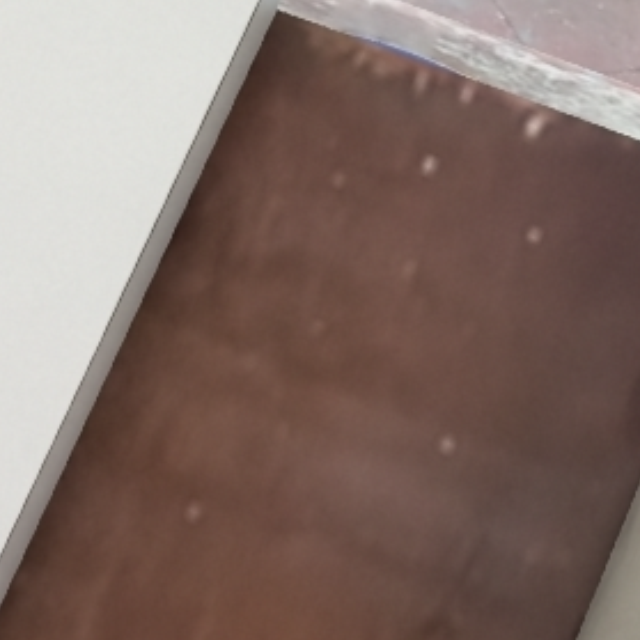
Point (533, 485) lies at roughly 169 millimetres from the camera.
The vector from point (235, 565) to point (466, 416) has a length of 49 millimetres.
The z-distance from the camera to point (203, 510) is 160 millimetres.
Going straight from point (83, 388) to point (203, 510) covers 31 millimetres.
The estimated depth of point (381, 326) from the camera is 173 millimetres.
